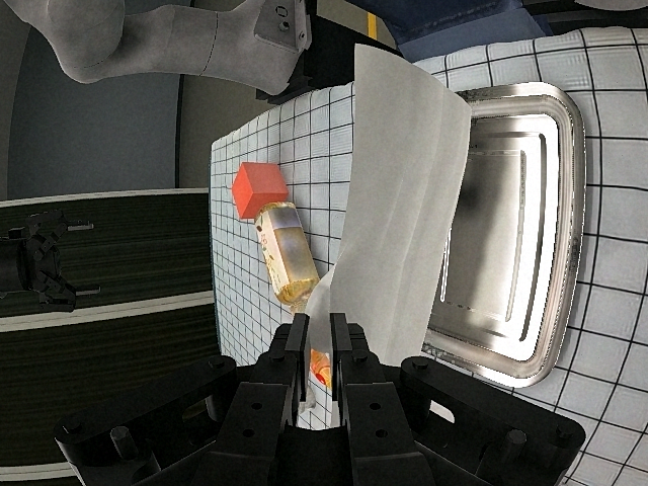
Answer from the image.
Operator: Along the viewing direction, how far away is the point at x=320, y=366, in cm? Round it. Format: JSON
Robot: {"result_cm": 37}
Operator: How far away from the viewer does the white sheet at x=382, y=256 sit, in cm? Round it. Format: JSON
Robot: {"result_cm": 16}
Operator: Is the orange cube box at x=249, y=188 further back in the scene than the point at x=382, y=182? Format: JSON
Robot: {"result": true}
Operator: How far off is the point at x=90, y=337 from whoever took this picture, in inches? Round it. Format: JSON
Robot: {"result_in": 33}
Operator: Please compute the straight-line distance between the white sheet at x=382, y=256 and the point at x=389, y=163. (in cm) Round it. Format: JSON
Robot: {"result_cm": 5}
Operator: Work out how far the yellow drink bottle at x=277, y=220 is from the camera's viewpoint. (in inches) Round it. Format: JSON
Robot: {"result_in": 18}
